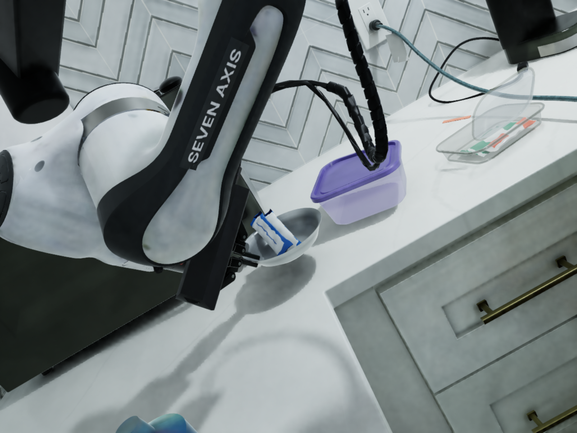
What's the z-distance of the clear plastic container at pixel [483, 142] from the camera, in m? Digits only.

0.70

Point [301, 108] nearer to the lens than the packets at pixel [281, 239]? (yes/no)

no

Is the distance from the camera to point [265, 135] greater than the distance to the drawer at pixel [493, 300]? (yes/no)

yes

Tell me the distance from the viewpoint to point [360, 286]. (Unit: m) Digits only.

0.62

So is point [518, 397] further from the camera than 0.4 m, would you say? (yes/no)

yes

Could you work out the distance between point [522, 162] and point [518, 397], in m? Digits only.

0.40

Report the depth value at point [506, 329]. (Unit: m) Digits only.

0.71

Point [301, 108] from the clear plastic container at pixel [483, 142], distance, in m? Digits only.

0.56

